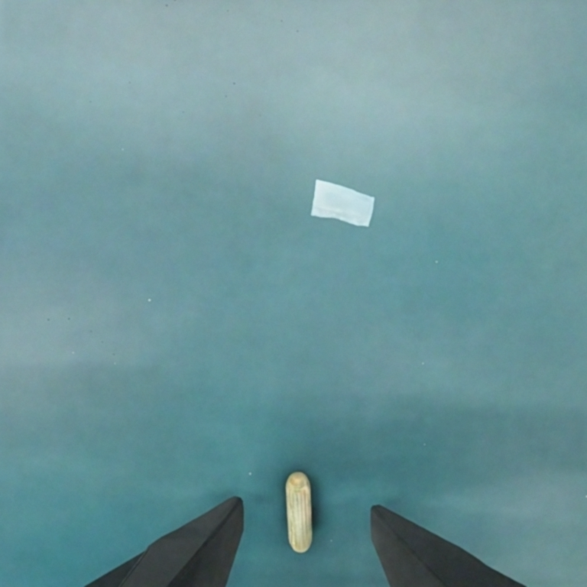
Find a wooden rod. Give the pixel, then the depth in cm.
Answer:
[301,511], 8.5 cm

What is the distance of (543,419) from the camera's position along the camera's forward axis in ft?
0.302

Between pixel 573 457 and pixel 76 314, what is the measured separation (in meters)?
0.174

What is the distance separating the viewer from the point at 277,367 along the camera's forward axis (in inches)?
3.40

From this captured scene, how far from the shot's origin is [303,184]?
79 mm

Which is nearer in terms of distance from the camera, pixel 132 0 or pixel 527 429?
pixel 132 0

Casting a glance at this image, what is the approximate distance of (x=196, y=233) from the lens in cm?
7.9

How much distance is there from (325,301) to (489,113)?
7.2 cm

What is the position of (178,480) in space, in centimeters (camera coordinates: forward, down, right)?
(9.1, 6.3, -3.9)

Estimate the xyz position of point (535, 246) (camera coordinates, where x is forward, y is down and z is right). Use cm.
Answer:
(8.3, -1.5, 7.5)

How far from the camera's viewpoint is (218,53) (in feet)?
0.239

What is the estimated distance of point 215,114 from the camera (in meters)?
0.075

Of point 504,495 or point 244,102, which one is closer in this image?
point 244,102

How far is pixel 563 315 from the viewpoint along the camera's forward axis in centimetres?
8.7

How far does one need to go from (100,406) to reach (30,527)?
0.171 ft

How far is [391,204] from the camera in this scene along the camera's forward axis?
80mm
